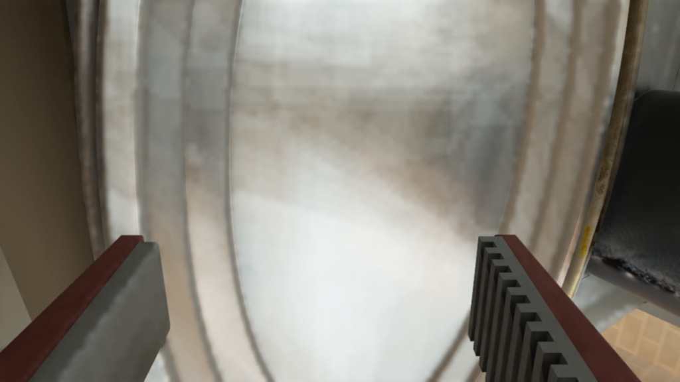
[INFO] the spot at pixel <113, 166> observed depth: 13 cm
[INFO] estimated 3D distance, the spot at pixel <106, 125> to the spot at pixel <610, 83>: 28 cm
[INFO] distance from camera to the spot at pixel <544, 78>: 29 cm
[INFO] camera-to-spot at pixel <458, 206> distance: 28 cm
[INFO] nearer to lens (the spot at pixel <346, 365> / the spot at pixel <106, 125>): the spot at pixel <106, 125>
